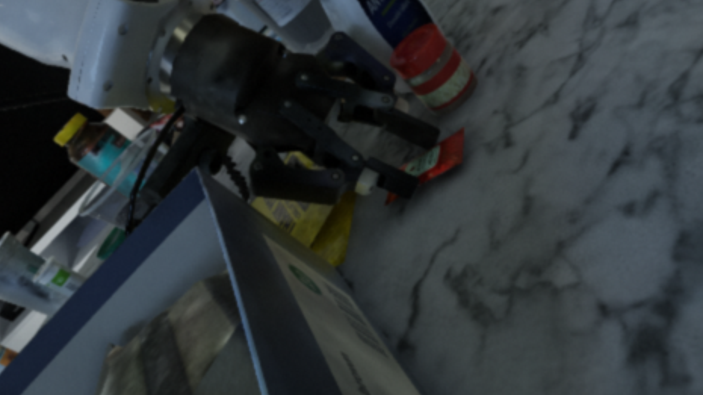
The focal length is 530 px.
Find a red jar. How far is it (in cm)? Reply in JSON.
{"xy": [451, 68], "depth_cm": 38.2}
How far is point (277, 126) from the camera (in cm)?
34.7
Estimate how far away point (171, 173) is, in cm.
39.1
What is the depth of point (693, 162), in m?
0.235
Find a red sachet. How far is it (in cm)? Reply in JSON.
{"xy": [448, 153], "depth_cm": 35.5}
